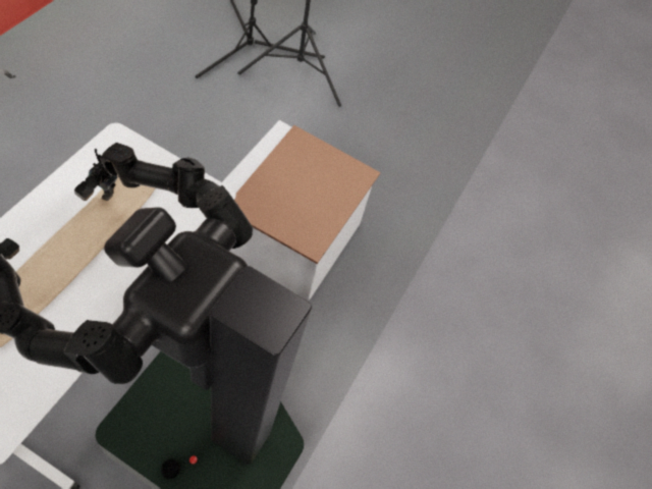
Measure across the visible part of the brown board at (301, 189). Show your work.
True span ≈ 50.0 cm
Endpoints: (262, 162), (347, 221)
Apparent span = sqrt((347 - 262)^2 + (221 - 162)^2) = 103 px
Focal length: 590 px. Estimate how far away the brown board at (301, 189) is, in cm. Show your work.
Depth = focal length * true span / apparent span = 590 * 50.0 / 103 = 286.4 cm
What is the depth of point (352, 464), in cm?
256.7
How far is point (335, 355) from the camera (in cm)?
281.9
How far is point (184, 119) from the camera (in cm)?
343.7
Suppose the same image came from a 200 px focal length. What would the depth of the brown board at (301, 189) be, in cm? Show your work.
Depth = focal length * true span / apparent span = 200 * 50.0 / 103 = 97.1 cm
